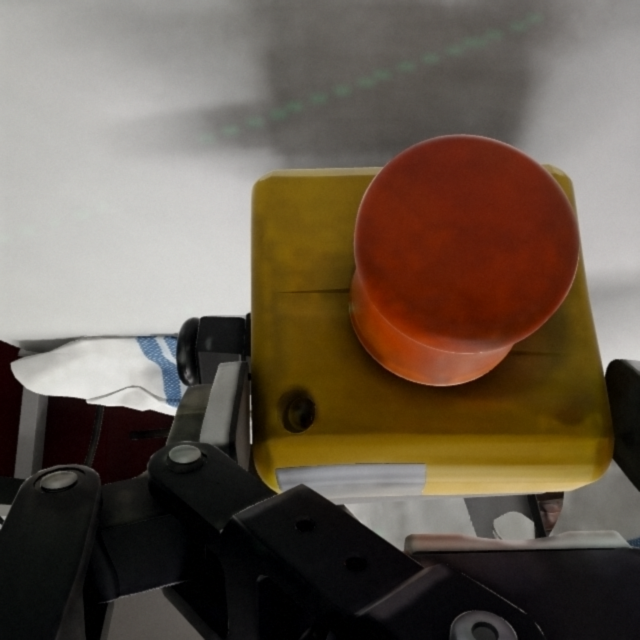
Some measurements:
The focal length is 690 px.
I want to know how far pixel (40, 37) is from the camera.

156 mm

pixel (514, 118) or the yellow emergency stop box located at (463, 325) nearer to camera

the yellow emergency stop box located at (463, 325)

So how far is pixel (40, 37) from the yellow emergency stop box located at (463, 325)?

119 mm

